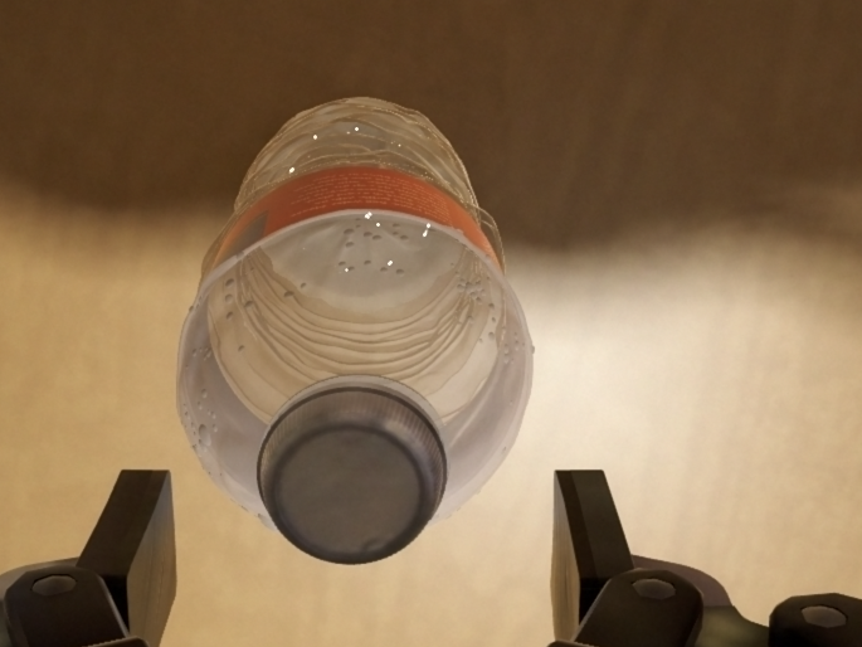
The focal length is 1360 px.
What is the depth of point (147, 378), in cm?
41.5
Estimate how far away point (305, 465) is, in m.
0.205
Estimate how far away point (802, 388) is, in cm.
42.0
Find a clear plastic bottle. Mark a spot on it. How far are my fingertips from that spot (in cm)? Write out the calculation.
Where the fingertips would meet: at (364, 515), depth: about 21.3 cm
Clear plastic bottle: at (361, 208), depth: about 25.0 cm
Forward = object depth - fingertip depth = 25.0 - 21.3 = 3.7 cm
Right of the fingertips: about -0.1 cm
Down from the fingertips: about -5.2 cm
Distance = sqrt(forward^2 + right^2 + down^2) = sqrt(3.7^2 + (-0.1)^2 + (-5.2)^2) = 6.4 cm
